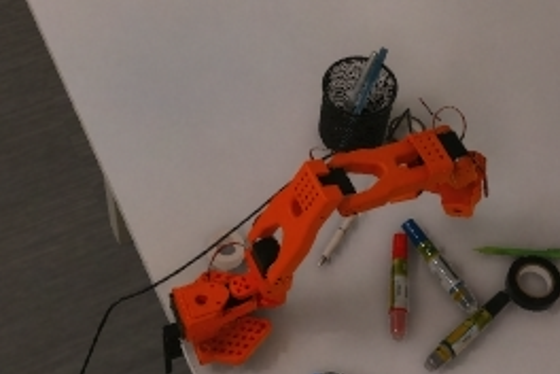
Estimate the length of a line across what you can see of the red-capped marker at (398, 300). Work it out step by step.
True size ≈ 10.0 cm
Endpoints: (398, 257), (398, 341)
Apparent size = 341 - 257 = 84 px
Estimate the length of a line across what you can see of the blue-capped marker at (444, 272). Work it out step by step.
True size ≈ 9.7 cm
Endpoints: (422, 244), (475, 310)
Apparent size = √((475 - 422)² + (310 - 244)²) = 85 px
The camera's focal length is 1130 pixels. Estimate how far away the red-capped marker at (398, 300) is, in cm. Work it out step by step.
Depth = focal length · true size / apparent size = 1130 · 10.0 / 84 = 134.5 cm
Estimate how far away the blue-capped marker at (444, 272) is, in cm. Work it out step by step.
Depth = focal length · true size / apparent size = 1130 · 9.7 / 85 = 129.0 cm
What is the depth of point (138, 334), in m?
2.049
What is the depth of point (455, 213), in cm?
124.8
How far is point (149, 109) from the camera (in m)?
1.458
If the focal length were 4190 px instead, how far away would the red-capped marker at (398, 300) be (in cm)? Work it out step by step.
Depth = focal length · true size / apparent size = 4190 · 10.0 / 84 = 498.8 cm
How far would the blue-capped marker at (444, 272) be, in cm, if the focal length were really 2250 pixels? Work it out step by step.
Depth = focal length · true size / apparent size = 2250 · 9.7 / 85 = 256.8 cm
